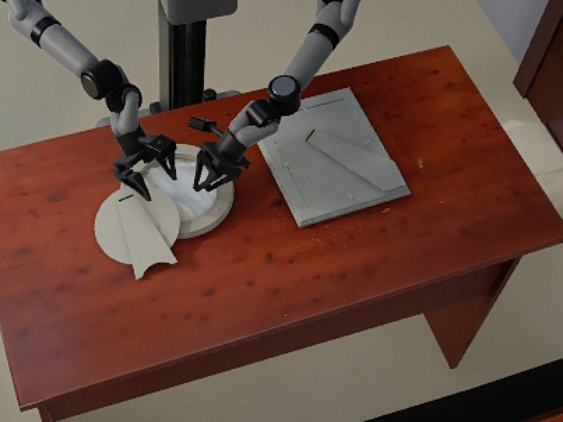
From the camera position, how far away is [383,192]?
2006mm

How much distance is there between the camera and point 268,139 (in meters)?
2.058

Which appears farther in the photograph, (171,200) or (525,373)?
(525,373)

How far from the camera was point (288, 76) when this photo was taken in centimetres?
182.7

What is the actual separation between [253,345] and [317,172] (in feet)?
1.355

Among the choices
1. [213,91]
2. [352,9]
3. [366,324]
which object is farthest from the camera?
[213,91]

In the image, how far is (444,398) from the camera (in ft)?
8.228

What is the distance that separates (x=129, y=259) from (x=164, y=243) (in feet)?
0.251

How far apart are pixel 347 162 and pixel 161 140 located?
453 mm

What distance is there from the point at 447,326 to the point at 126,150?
1.165 meters

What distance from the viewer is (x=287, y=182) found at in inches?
78.60

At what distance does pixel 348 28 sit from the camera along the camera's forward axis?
1909mm

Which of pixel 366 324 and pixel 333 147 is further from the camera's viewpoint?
pixel 366 324

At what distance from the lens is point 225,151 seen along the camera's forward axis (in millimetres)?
1831

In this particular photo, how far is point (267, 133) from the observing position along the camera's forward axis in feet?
5.984

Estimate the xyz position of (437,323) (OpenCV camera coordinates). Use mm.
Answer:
(444, 319, 2645)

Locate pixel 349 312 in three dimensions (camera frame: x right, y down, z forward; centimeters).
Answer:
(15.5, 23.0, 211.0)
